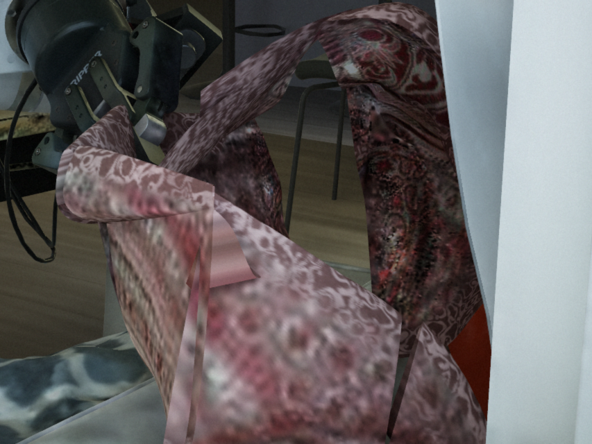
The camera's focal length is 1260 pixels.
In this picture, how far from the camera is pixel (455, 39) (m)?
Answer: 0.607
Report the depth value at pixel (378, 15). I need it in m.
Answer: 0.772
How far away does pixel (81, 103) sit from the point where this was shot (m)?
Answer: 0.819
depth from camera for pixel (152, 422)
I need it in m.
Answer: 0.760
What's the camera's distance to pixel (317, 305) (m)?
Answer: 0.617
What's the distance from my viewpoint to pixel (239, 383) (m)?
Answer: 0.592
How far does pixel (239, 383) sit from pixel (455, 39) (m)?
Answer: 0.195
